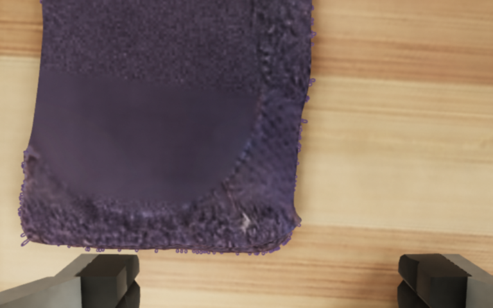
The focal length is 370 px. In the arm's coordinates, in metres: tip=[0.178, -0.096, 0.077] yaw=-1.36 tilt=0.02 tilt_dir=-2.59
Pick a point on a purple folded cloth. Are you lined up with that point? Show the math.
Purple folded cloth: at (149, 170)
Where the gripper would land: (262, 237)
Offset right in the image ≈ -0.042 m
Offset up in the image ≈ 0.024 m
Image right, in the arm's axes = (cos(yaw), sin(yaw)) = (cos(-1.36), sin(-1.36)) = (0.209, -0.978)
Image up, in the arm's axes = (-sin(yaw), cos(yaw)) = (0.978, 0.209)
Move = offset right × image right + offset up × image up = -0.042 × (0.209, -0.978) + 0.024 × (0.978, 0.209) = (0.015, 0.046) m
Target = tip + move = (0.178, -0.096) + (0.015, 0.046) = (0.193, -0.050) m
Distance to move = √(0.015² + 0.046²) = 0.048 m
Lined up (within 0.02 m)? 0.048 ≥ 0.02, so no
